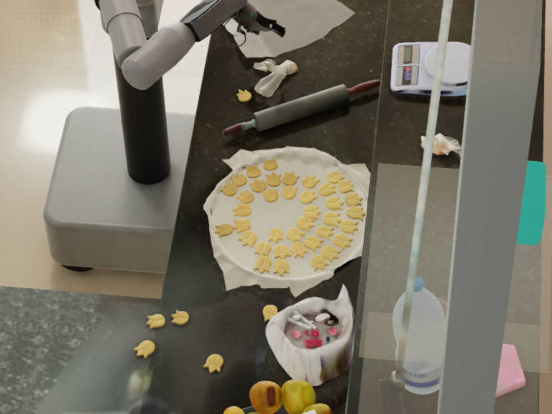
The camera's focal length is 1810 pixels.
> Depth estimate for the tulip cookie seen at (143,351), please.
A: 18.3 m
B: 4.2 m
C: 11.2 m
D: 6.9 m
B
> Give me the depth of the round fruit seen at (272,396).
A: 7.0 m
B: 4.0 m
B
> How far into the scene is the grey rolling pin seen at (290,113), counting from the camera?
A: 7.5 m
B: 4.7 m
B
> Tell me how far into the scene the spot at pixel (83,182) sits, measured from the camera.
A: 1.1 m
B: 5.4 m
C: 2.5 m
B
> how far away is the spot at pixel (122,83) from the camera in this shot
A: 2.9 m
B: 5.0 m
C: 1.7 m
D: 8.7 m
B
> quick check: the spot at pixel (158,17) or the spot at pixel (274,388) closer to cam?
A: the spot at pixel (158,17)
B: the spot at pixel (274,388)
B
